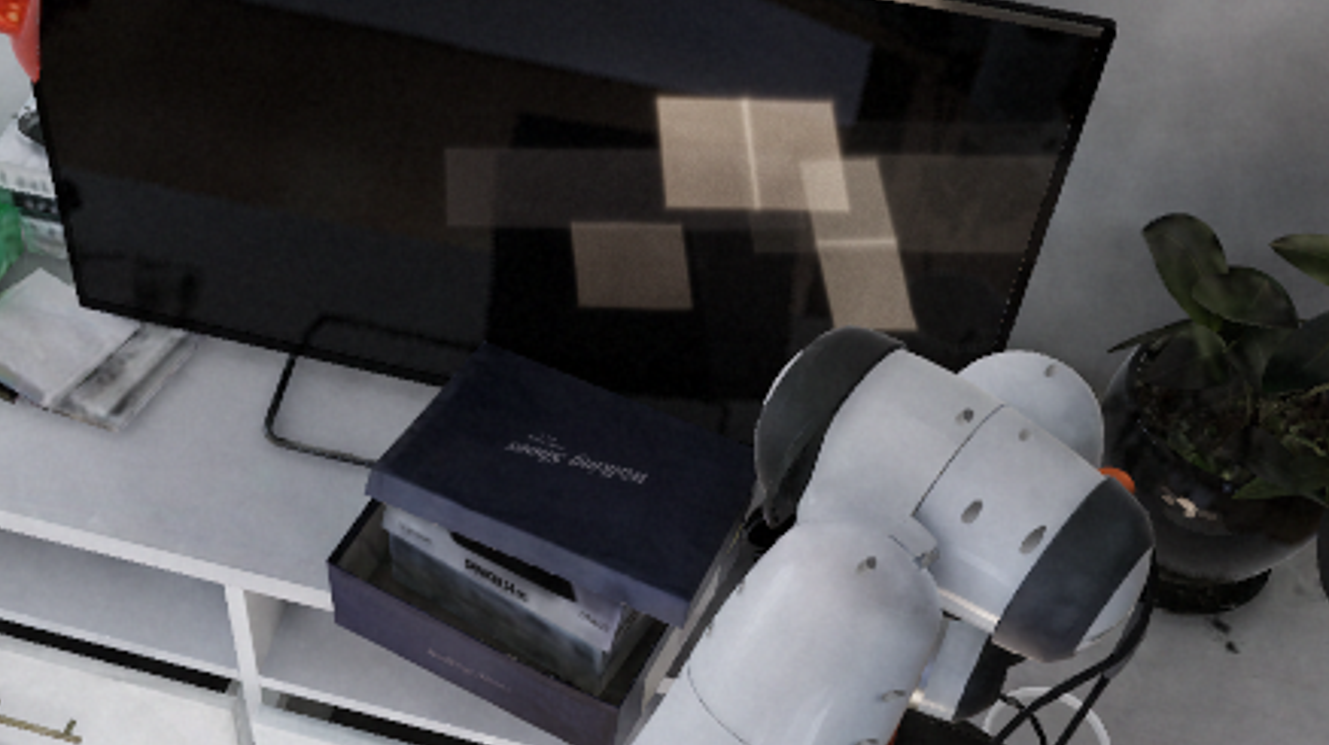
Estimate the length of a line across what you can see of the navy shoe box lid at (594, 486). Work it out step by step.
True span ≈ 31.1 cm
Edges: (422, 413), (729, 544)
Span in pixels = √((729 − 422)² + (544 − 413)²) = 334 px
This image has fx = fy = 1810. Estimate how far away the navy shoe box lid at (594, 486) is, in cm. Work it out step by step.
Depth = focal length × true span ÷ span in pixels = 1810 × 31.1 ÷ 334 = 168.5 cm
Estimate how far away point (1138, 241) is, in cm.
183.4
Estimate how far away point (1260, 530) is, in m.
1.611
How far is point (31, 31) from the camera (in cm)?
155.6
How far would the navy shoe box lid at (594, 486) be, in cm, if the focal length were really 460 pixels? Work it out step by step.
Depth = focal length × true span ÷ span in pixels = 460 × 31.1 ÷ 334 = 42.8 cm
